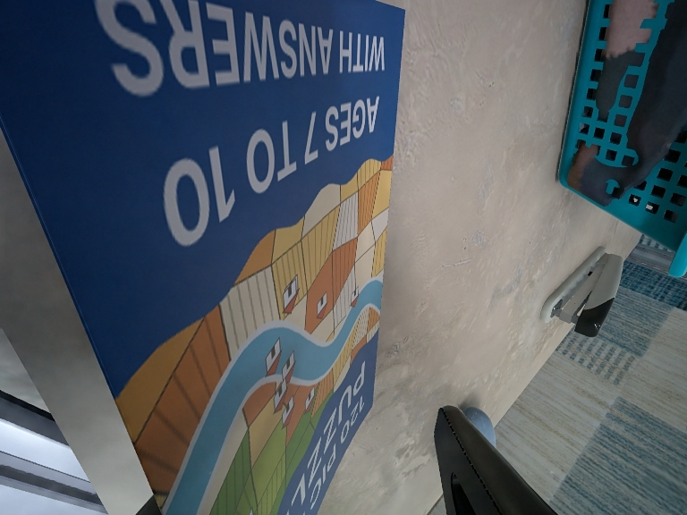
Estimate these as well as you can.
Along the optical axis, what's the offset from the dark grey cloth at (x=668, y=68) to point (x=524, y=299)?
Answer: It's 0.188 meters farther away.
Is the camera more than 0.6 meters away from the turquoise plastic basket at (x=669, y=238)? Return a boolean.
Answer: False
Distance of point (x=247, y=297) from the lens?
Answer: Estimated at 0.066 meters.
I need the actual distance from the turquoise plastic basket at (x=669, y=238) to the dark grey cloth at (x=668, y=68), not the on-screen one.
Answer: approx 0.112 meters
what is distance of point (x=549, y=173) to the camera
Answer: It's roughly 0.303 meters from the lens.
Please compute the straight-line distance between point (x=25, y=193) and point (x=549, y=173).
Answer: roughly 0.336 meters
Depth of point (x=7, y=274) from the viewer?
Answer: That's 0.080 meters.
